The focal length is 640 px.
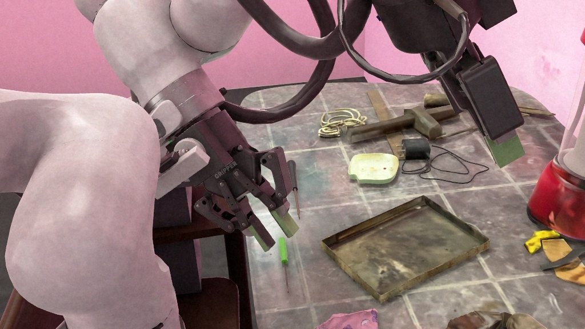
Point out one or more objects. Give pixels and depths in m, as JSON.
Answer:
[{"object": "flat wooden slat", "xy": [381, 107], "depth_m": 1.447}, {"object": "black charger", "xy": [411, 152], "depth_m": 1.243}, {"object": "green handled screwdriver", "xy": [284, 250], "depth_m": 1.022}, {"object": "shallow cream tray", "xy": [376, 169], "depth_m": 1.230}, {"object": "shallow metal tray", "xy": [381, 258], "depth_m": 1.010}]

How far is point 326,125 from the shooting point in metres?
1.347

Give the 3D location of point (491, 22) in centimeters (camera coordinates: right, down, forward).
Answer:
(14.8, -10.5, 47.2)

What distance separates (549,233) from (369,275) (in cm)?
30.9

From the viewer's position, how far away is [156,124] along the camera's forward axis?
2.396 feet

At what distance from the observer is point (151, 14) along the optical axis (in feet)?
2.437

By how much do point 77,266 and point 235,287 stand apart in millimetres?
998

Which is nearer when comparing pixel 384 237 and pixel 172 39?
pixel 172 39

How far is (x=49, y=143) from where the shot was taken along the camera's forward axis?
56.8 centimetres

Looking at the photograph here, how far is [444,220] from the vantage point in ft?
3.570

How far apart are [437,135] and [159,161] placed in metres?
0.803

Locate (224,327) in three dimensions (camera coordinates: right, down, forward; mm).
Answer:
(-144, 344, 1344)

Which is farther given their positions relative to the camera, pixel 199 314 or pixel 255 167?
pixel 199 314

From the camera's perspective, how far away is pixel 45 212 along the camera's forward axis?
47.8cm

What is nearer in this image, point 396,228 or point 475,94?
point 475,94

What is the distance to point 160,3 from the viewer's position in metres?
0.766

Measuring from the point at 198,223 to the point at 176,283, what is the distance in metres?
0.169

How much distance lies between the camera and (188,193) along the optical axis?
4.399ft
